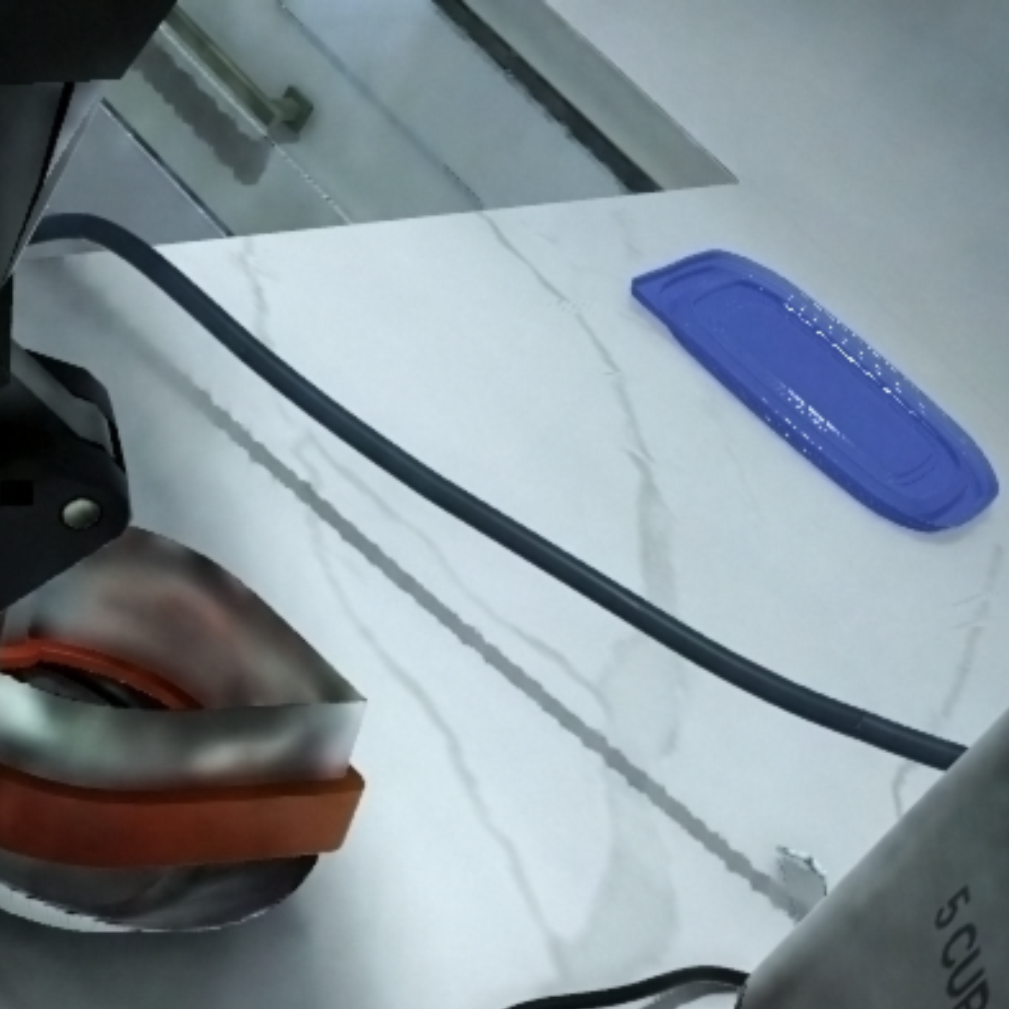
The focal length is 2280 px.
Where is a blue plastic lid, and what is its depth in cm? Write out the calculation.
Location: (804, 365)
Edge pixels: (674, 262), (973, 518)
Apparent span = √((973 - 674)² + (518 - 262)²) = 394 px
Real span ≈ 16.4 cm
Distance = focal length · real span / apparent span = 2280 · 16.4 / 394 = 94.9 cm
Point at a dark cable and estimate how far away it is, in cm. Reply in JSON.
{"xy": [424, 478], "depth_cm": 67.4}
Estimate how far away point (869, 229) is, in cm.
113.1
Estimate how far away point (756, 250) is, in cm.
104.0
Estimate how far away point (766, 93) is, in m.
1.20
